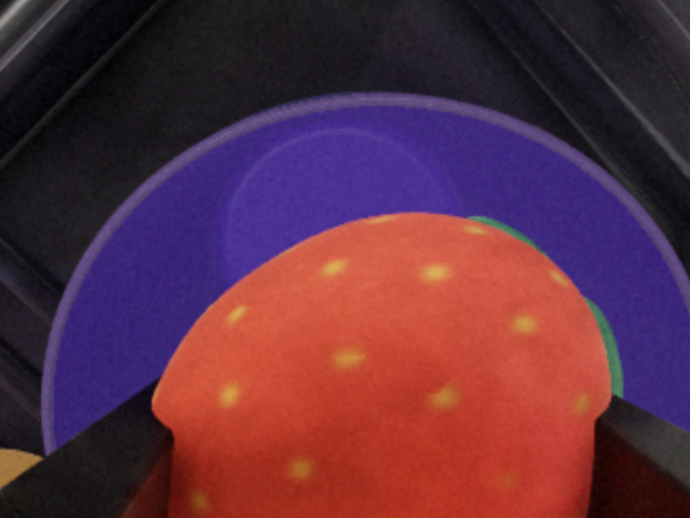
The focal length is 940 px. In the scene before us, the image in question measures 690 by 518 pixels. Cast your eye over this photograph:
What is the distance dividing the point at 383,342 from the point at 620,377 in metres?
0.036

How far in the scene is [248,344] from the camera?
3.44 inches

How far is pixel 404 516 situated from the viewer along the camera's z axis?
0.083m

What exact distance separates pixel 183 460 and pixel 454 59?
116 mm

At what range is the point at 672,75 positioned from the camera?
0.536 ft

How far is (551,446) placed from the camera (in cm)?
9.1

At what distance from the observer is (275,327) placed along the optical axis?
8.8 cm

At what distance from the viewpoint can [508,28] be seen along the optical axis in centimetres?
17.9

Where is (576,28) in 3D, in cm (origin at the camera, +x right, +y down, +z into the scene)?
(3.9, -3.9, 16.0)

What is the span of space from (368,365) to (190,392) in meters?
0.017

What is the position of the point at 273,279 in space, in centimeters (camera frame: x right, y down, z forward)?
(-0.7, 0.2, 9.4)

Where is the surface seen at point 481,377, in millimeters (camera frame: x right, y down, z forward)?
(12, 11, 87)

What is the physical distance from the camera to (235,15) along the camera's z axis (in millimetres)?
176

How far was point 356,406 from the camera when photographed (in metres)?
0.083

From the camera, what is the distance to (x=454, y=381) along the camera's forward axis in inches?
3.39
